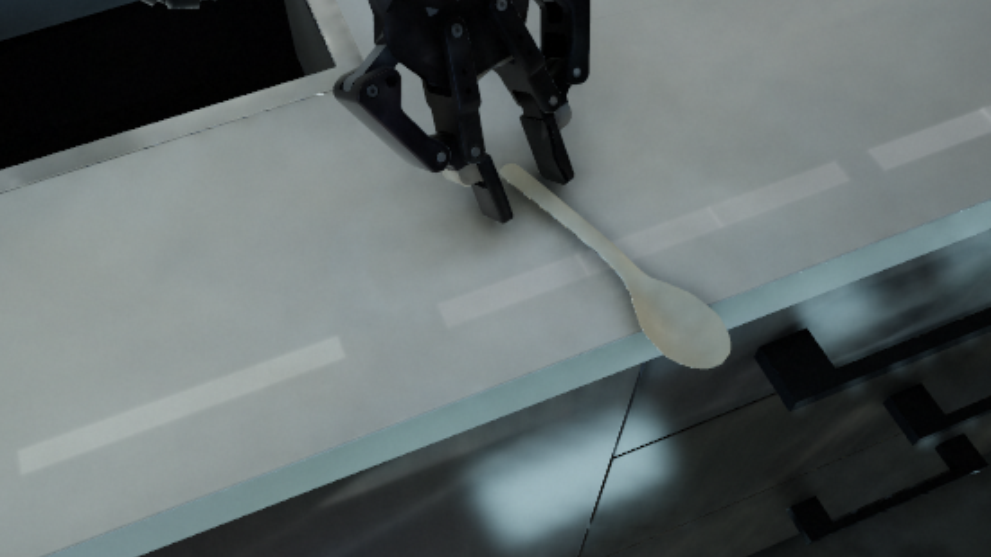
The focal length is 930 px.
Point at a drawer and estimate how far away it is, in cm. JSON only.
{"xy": [821, 498], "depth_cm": 105.0}
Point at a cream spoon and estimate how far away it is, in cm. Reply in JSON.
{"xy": [686, 342], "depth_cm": 43.0}
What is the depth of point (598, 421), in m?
0.557
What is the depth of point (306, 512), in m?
0.500
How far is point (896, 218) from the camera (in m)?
0.464
